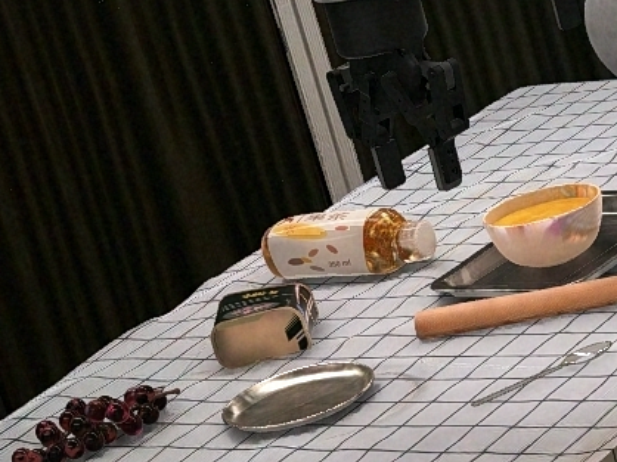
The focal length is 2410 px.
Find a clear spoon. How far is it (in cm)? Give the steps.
Position in the image: (576, 356)
Edges: (471, 404), (612, 343)
Size in the image = √((612 − 471)² + (404 − 343)²) = 154 px
Physical size ≈ 13.5 cm
Distance = focal length × physical size ÷ size in the image = 2410 × 13.5 ÷ 154 = 211.3 cm
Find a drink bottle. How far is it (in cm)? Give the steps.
Position in the image: (337, 253)
Edges: (332, 211), (335, 275)
Size in the image = √((335 − 332)² + (275 − 211)²) = 64 px
Physical size ≈ 6.6 cm
Distance = focal length × physical size ÷ size in the image = 2410 × 6.6 ÷ 64 = 248.5 cm
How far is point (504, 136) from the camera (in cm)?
284.1
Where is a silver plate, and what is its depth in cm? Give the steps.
Position in the image: (279, 411)
Edges: (223, 422), (373, 372)
Size in the image = √((373 − 223)² + (422 − 372)²) = 158 px
Physical size ≈ 13.9 cm
Distance = focal length × physical size ÷ size in the image = 2410 × 13.9 ÷ 158 = 212.0 cm
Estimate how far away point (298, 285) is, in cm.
233.0
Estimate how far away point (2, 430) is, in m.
2.261
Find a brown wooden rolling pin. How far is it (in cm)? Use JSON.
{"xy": [509, 306], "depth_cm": 217.4}
